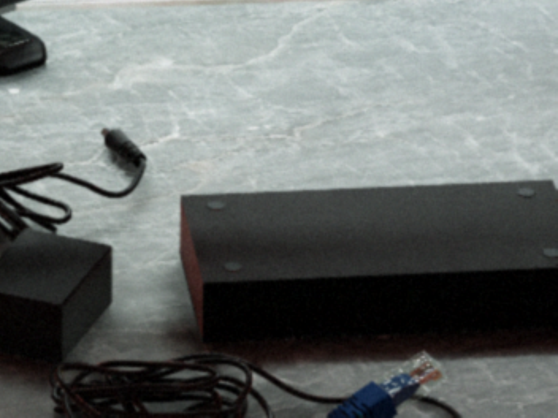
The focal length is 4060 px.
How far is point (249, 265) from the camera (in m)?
1.465
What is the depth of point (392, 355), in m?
1.457
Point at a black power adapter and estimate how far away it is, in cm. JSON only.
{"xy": [35, 309], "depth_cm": 144.6}
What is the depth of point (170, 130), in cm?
161.9
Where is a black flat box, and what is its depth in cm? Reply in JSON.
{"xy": [352, 235], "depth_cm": 148.5}
